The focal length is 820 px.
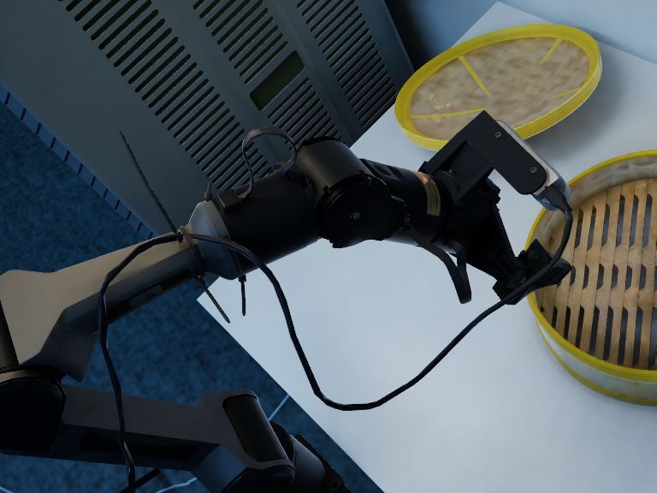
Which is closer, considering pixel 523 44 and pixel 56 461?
pixel 523 44

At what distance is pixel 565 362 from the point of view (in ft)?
2.725

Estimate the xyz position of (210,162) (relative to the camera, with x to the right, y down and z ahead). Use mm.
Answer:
(-175, -124, 1207)

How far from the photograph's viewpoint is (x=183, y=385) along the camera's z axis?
1.971 m

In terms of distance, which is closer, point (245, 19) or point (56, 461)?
point (245, 19)

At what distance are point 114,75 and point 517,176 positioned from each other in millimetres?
617

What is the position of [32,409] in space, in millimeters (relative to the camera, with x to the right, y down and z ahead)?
(-187, 103, 519)

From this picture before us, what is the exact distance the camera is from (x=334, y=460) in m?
1.717

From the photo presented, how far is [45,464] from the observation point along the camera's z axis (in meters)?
2.003

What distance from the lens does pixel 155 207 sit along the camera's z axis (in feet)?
3.851

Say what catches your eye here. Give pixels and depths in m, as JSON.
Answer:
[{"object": "bamboo steamer basket", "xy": [608, 378], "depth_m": 0.776}, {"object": "woven bamboo steamer lid", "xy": [515, 79], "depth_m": 1.063}]

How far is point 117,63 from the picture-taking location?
3.391ft

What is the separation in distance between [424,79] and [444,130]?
12.3 centimetres

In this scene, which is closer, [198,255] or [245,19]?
[198,255]

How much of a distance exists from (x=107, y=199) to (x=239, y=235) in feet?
2.450

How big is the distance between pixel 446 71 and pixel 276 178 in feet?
2.034

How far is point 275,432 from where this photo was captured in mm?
790

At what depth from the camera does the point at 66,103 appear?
1007 mm
